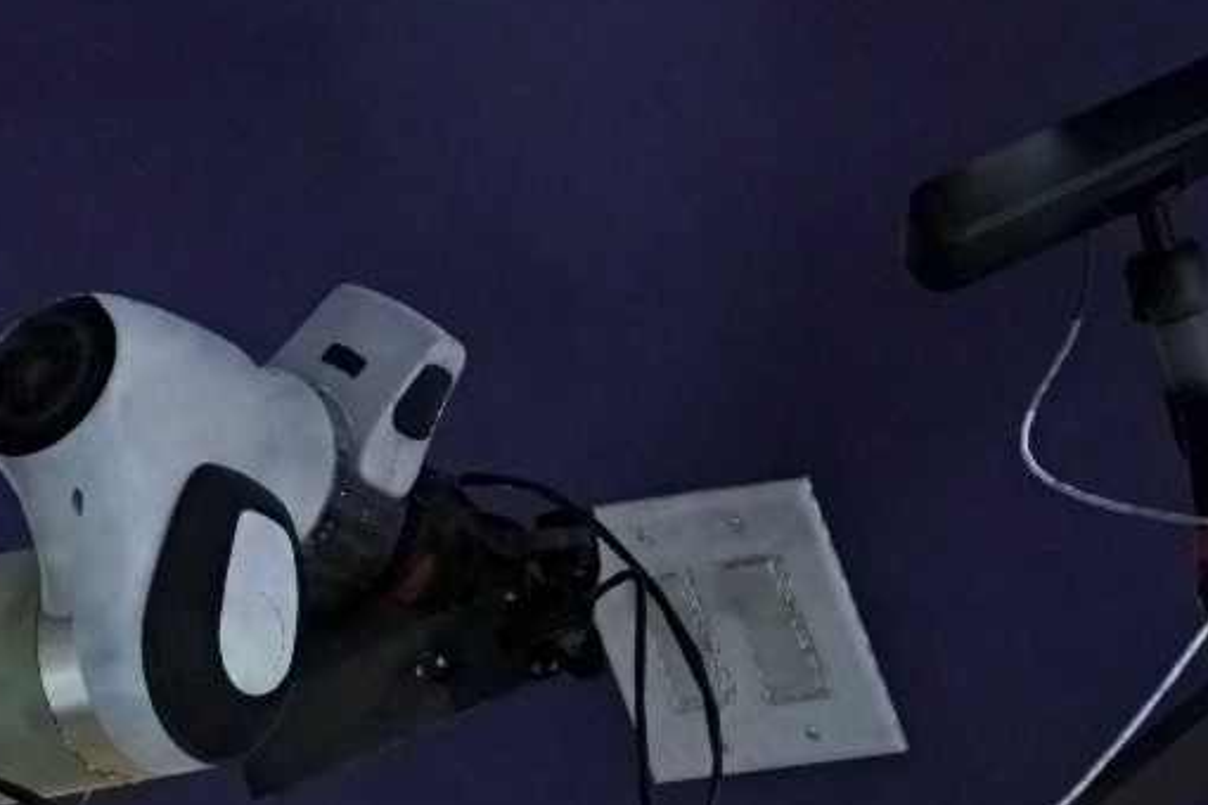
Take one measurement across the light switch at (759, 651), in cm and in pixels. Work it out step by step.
Real span ≈ 12.6 cm
Edges: (699, 490), (801, 764)
Apparent span = √((801 − 699)² + (764 − 490)²) = 292 px
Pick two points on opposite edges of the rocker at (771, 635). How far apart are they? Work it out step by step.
Real span ≈ 6.3 cm
Edges: (743, 561), (794, 696)
Apparent span = √((794 − 743)² + (696 − 561)²) = 144 px
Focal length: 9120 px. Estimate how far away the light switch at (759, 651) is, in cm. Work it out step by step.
Distance from the camera = focal length × real span ÷ apparent span = 9120 × 12.6 ÷ 292 = 393.5 cm
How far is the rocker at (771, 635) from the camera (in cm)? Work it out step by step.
Distance from the camera = focal length × real span ÷ apparent span = 9120 × 6.3 ÷ 144 = 399.0 cm
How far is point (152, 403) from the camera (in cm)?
342.2
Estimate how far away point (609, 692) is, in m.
3.851
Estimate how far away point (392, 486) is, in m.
3.521
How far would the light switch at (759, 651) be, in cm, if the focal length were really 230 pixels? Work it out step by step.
Distance from the camera = focal length × real span ÷ apparent span = 230 × 12.6 ÷ 292 = 9.9 cm
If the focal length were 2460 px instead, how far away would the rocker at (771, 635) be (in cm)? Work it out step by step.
Distance from the camera = focal length × real span ÷ apparent span = 2460 × 6.3 ÷ 144 = 107.6 cm
